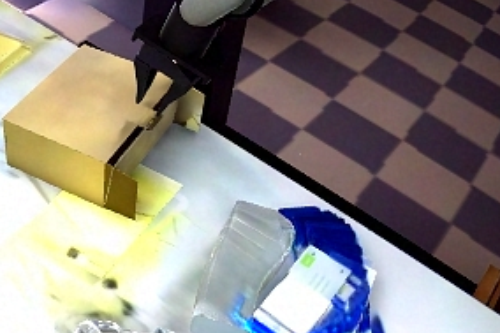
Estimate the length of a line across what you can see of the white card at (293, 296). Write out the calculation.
True size ≈ 6.7 cm
Endpoints: (278, 285), (322, 316)
Apparent size = sqrt((322 - 278)^2 + (316 - 285)^2) = 54 px
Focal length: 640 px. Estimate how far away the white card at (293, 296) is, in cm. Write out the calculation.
Depth = focal length * true size / apparent size = 640 * 6.7 / 54 = 79.4 cm
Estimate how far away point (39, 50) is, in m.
1.09
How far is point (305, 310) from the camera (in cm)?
76.4
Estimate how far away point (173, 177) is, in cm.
93.2
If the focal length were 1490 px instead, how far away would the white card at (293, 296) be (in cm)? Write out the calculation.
Depth = focal length * true size / apparent size = 1490 * 6.7 / 54 = 184.9 cm
